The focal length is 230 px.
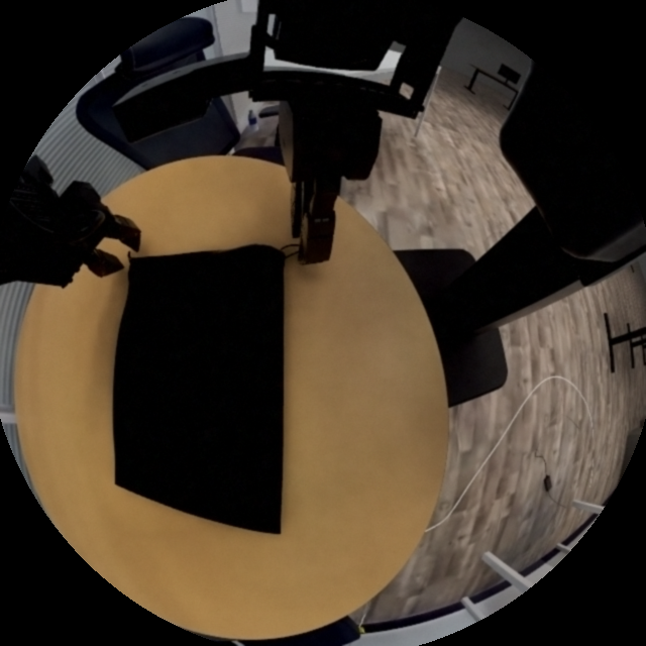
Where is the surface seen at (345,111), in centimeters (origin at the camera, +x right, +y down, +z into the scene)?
(1.2, -11.3, 8.7)

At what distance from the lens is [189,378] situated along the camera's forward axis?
226 mm

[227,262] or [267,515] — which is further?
[227,262]

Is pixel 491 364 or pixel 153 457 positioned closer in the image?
pixel 153 457

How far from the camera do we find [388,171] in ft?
4.36

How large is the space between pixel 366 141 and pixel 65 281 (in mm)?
256

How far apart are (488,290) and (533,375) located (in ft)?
3.73

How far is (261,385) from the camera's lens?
0.742ft

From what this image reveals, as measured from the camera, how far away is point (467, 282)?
49.2 cm

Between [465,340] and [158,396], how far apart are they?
83.7 cm

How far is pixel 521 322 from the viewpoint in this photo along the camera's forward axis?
1063 millimetres

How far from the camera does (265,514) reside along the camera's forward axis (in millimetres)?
185

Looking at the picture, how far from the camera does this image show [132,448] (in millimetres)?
196

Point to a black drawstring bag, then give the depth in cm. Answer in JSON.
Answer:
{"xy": [205, 384], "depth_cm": 22.4}

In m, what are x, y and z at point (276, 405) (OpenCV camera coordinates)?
(-0.048, 0.085, 0.226)

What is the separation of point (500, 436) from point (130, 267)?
154.2 centimetres

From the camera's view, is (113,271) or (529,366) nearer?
(113,271)

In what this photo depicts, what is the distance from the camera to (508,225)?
1.28m
